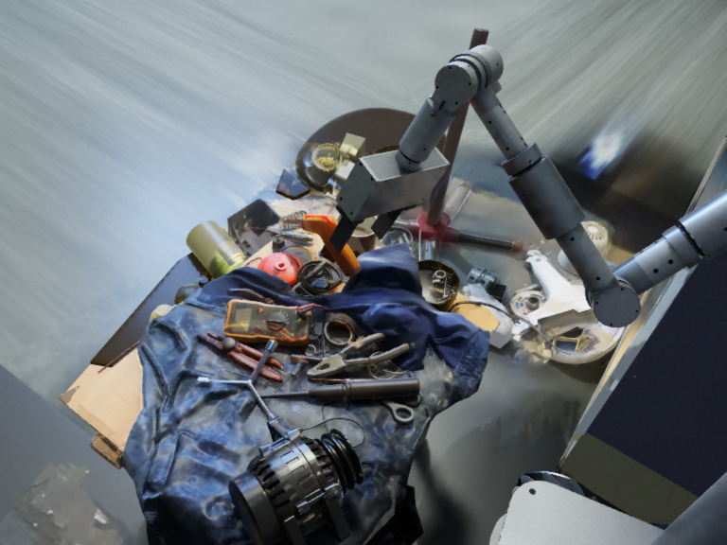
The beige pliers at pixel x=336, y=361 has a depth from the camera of 1165 millimetres.
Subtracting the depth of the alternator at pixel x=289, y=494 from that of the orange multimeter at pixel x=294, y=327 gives 304 millimetres.
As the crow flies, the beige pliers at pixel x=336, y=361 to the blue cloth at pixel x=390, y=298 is 165 millimetres.
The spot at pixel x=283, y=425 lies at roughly 975 millimetres from the camera.
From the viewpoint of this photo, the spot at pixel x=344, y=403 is 1143 millimetres away.
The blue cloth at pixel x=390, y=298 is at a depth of 1238 millimetres.
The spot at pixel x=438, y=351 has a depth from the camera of 1213 millimetres.
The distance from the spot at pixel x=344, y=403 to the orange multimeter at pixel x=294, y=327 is 165 millimetres.
